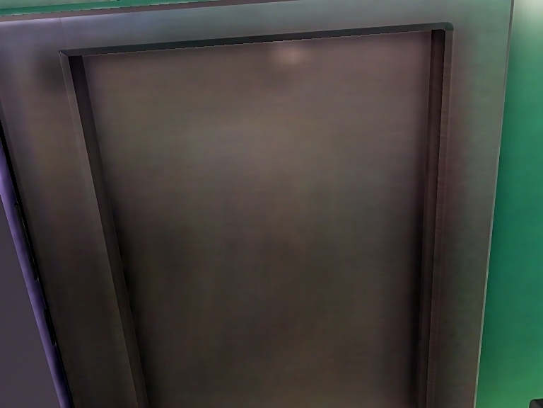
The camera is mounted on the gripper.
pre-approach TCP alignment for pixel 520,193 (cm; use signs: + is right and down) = [+7.0, -1.6]
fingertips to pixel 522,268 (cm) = 10.2
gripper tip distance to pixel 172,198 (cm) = 6.5
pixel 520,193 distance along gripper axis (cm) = 6.9
